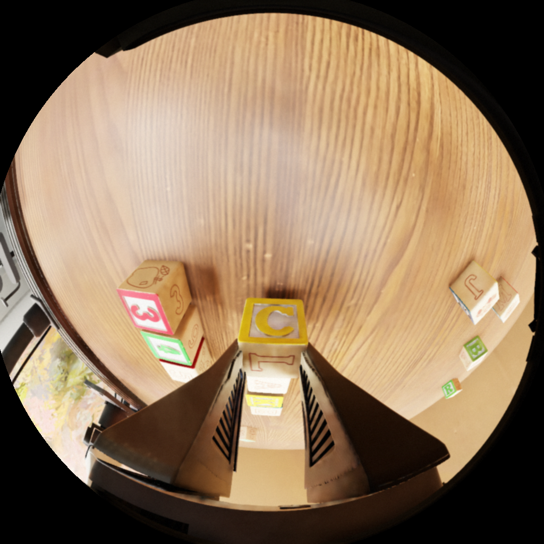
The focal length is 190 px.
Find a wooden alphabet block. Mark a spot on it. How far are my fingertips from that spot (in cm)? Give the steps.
Where the fingertips would meet: at (272, 350), depth ≈ 9.5 cm
Wooden alphabet block: at (273, 347), depth ≈ 7.6 cm
Ahead = object depth − fingertip depth = 7.6 − 9.5 = -1.9 cm
Right of the fingertips ≈ 0.0 cm
Down from the fingertips ≈ -0.9 cm
Distance = √(ahead² + right² + down²) = √((-1.9)² + 0.0² + (-0.9)²) = 2.1 cm
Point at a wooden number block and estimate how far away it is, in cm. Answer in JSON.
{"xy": [149, 297], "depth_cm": 7.8}
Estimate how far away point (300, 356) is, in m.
0.08
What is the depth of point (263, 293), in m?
0.11
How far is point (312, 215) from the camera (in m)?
0.09
